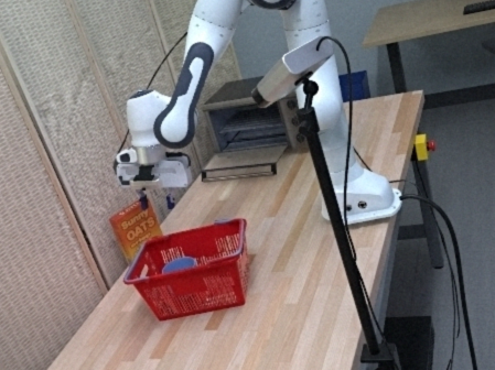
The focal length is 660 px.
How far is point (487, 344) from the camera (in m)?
2.353
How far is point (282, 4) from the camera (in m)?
1.513
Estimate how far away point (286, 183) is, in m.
2.162
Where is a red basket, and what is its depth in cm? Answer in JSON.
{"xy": [235, 280], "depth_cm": 157.0}
